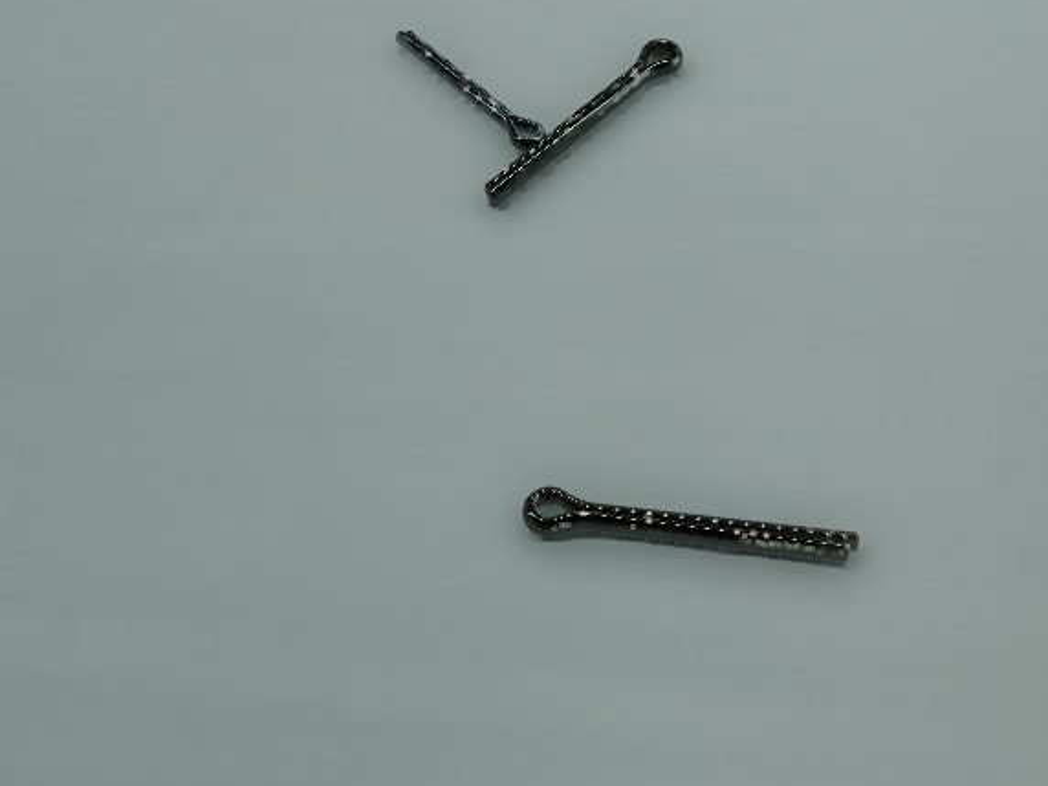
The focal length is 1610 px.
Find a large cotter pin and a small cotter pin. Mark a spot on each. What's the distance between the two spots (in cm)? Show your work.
Large cotter pin: pixel (665, 521), depth ≈ 25.7 cm
Small cotter pin: pixel (506, 120), depth ≈ 31.0 cm
Gap in the image plane ≈ 7.8 cm
Depth gap = 31.0 - 25.7 = 5.3 cm
Straight-line distance = √(gap in the image plane² + depth gap²) = √(7.8² + 5.3²) = 9.4 cm
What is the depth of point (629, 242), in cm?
29.7
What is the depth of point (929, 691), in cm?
24.5
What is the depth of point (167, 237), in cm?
29.4
